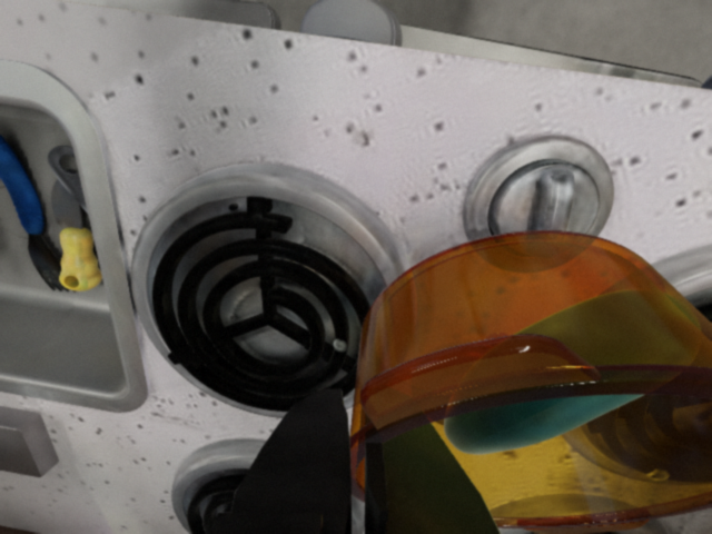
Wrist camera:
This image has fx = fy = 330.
The distance of the spot at (174, 9) from the blue handled utensil seen at (39, 251) is about 19 cm.
The knife seen at (75, 246) and the spot at (414, 17) sit about 65 cm from each other.
The spot at (211, 160) lies at a distance from the spot at (498, 49) of about 20 cm.
